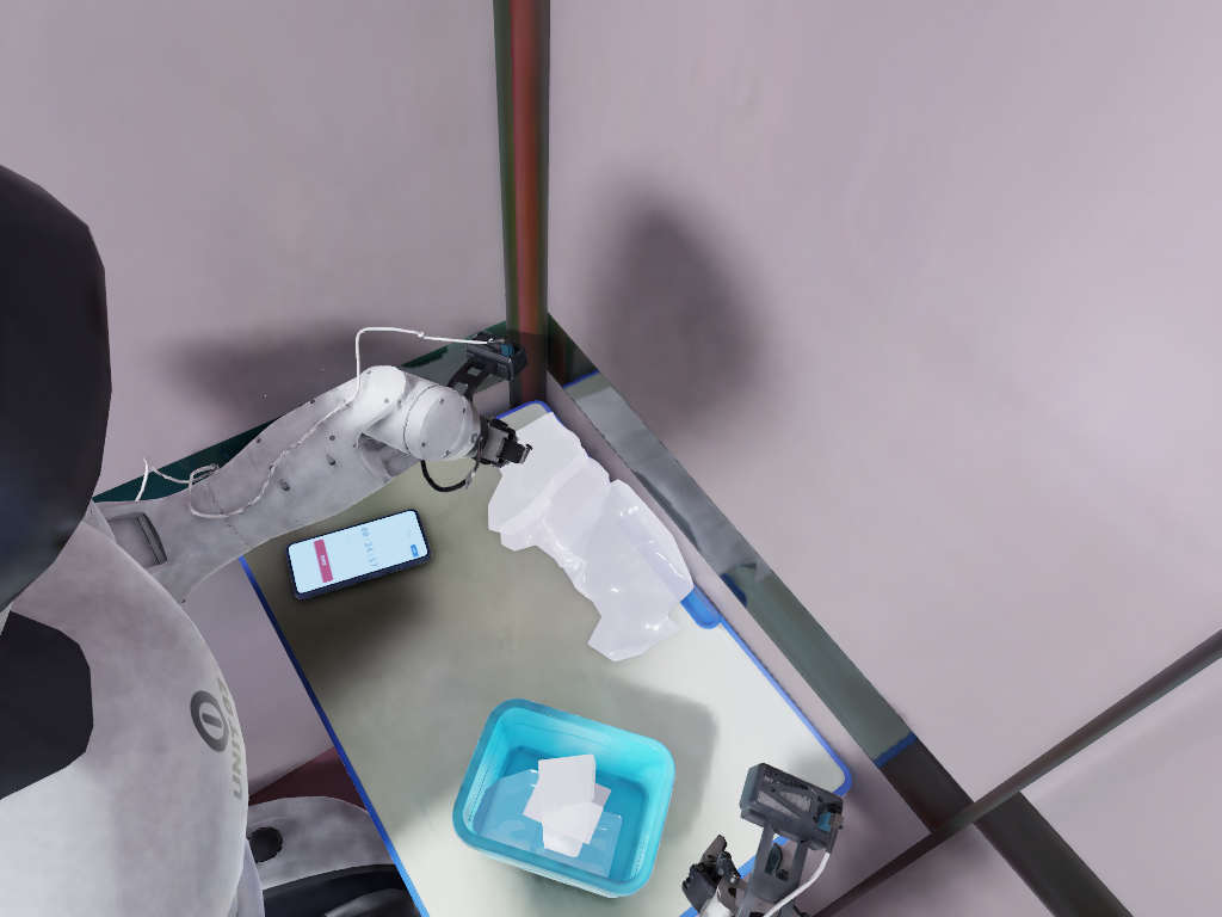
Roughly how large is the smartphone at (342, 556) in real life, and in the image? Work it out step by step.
Actual span ≈ 16.5 cm
Edge pixels: (290, 573), (424, 532)
Span in pixels = √((424 − 290)² + (573 − 532)²) = 140 px
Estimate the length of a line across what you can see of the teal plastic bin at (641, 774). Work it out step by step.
Actual span ≈ 19.2 cm
Edge pixels: (469, 765), (663, 828)
Span in pixels = √((663 − 469)² + (828 − 765)²) = 204 px
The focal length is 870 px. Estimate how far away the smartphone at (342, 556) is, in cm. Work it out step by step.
Distance from the camera = focal length × actual span ÷ span in pixels = 870 × 16.5 ÷ 140 = 102.5 cm
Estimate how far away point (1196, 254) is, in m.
0.424
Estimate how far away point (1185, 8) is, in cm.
38.4
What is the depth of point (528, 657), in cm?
101.5
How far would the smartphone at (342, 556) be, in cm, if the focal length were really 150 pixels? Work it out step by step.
Distance from the camera = focal length × actual span ÷ span in pixels = 150 × 16.5 ÷ 140 = 17.7 cm
